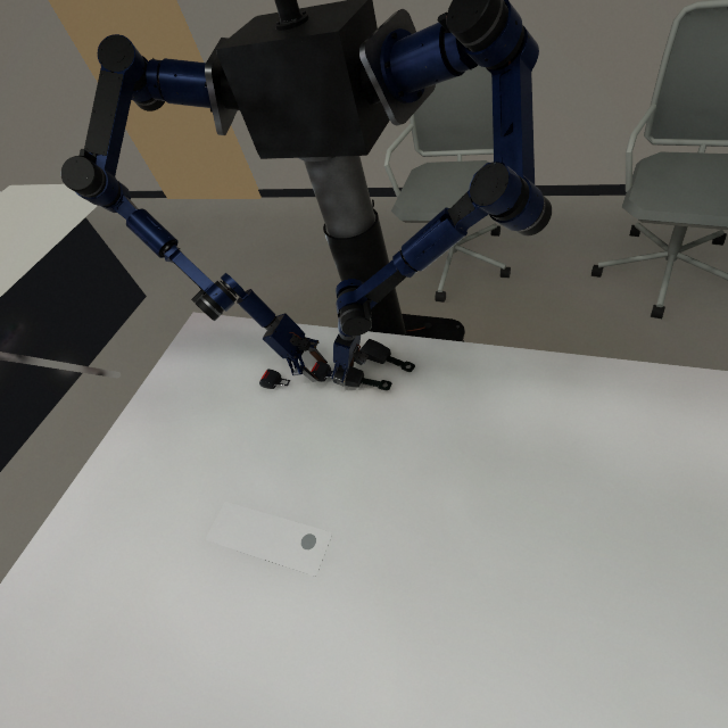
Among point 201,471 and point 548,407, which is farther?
point 201,471

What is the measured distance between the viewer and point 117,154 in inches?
43.19

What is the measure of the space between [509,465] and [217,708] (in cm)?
73.5

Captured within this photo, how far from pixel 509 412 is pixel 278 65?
900mm

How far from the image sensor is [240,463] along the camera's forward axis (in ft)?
4.010

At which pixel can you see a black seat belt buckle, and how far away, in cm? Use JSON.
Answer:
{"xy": [370, 347], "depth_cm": 132.7}

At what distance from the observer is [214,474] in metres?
1.219

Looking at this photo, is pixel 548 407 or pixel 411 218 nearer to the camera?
pixel 548 407

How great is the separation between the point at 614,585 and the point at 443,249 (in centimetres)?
67.5

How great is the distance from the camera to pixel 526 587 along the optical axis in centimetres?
90.0

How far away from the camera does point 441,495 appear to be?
1049mm

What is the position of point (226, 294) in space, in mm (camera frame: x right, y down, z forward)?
(-319, -163, 1125)

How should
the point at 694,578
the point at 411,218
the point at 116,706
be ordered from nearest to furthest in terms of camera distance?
the point at 694,578 → the point at 116,706 → the point at 411,218

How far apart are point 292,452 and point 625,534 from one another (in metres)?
0.740

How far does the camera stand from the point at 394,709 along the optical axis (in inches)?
32.63

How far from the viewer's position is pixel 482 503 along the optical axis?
1018 mm

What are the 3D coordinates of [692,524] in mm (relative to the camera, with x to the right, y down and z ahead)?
(612, 300, 903)

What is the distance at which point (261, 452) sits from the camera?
1.230 metres
